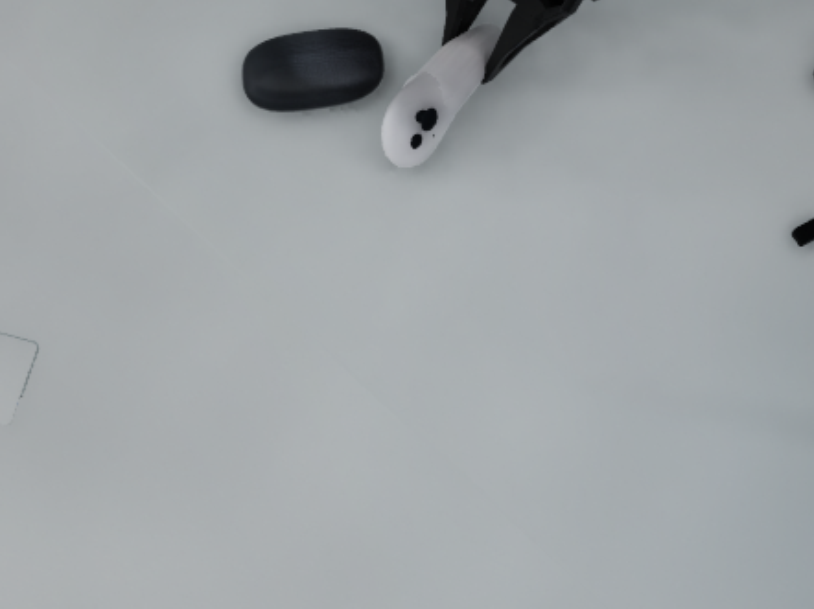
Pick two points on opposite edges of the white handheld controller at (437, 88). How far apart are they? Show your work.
Physical size ≈ 3.9 cm
Opposite edges: (415, 73), (462, 106)
Apparent size = √((462 - 415)² + (106 - 73)²) = 57 px
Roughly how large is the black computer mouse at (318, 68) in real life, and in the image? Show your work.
Physical size ≈ 10.3 cm
Opposite edges: (241, 80), (384, 59)
Apparent size = √((384 - 241)² + (80 - 59)²) = 145 px
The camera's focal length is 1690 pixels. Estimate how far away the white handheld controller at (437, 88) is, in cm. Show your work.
Depth = focal length · physical size / apparent size = 1690 · 3.9 / 57 = 115.6 cm
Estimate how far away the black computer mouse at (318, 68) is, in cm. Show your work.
Depth = focal length · physical size / apparent size = 1690 · 10.3 / 145 = 120.0 cm
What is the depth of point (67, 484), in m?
1.11
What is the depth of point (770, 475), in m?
1.08
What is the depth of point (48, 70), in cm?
122.9
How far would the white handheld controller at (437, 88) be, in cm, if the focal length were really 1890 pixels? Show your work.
Depth = focal length · physical size / apparent size = 1890 · 3.9 / 57 = 129.3 cm
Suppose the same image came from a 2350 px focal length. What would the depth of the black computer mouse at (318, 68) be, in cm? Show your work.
Depth = focal length · physical size / apparent size = 2350 · 10.3 / 145 = 166.9 cm
